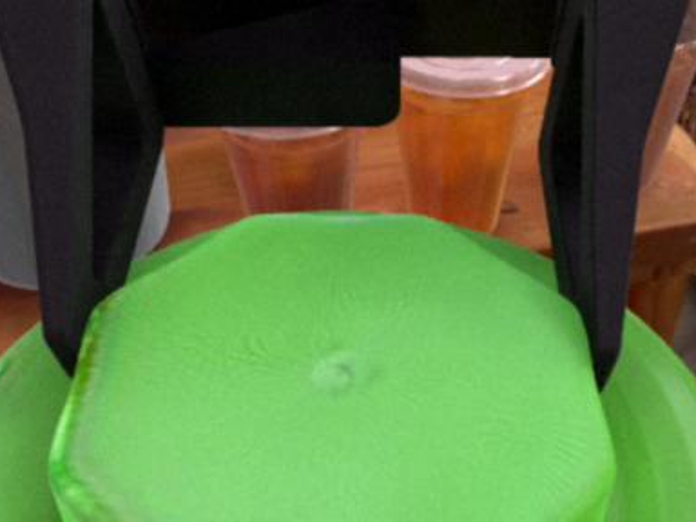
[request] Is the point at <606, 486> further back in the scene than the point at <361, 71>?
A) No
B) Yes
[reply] A
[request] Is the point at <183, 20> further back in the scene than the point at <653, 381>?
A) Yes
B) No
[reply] A
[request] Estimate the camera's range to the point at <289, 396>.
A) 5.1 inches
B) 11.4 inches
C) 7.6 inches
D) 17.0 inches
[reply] A
